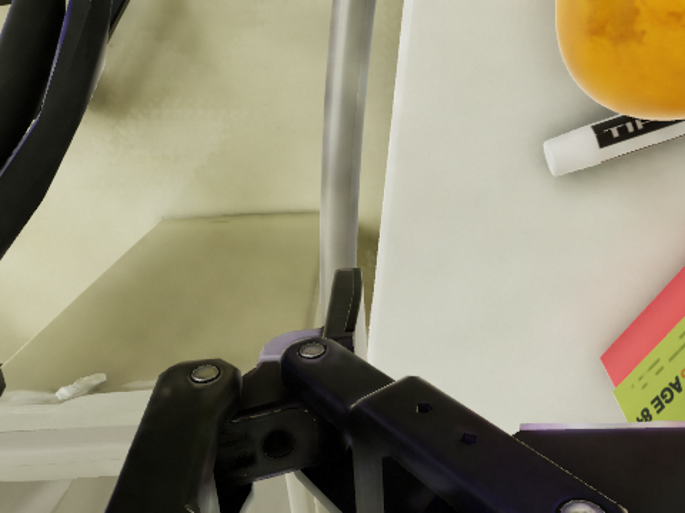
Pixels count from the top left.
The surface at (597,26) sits 19.4 cm from the camera.
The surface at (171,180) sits 121.1 cm from the camera.
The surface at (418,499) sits 10.1 cm from the camera.
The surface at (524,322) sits 31.1 cm from the camera.
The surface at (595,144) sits 25.5 cm from the camera.
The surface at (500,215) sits 28.9 cm from the camera.
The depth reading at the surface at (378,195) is 119.2 cm.
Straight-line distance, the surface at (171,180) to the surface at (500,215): 101.0 cm.
